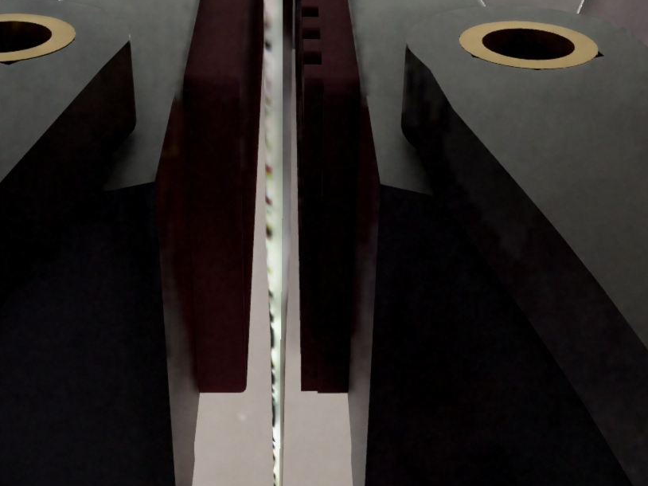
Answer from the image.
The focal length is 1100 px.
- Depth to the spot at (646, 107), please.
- 4.2 centimeters
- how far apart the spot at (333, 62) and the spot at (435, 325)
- 1.9 centimeters
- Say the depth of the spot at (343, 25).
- 6.8 centimeters
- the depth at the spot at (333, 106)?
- 6.0 centimeters
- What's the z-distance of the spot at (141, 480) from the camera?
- 5.3 centimeters
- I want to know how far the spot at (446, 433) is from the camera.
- 5.2 centimeters
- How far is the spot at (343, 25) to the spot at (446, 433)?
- 2.8 centimeters
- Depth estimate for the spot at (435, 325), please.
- 4.9 centimeters
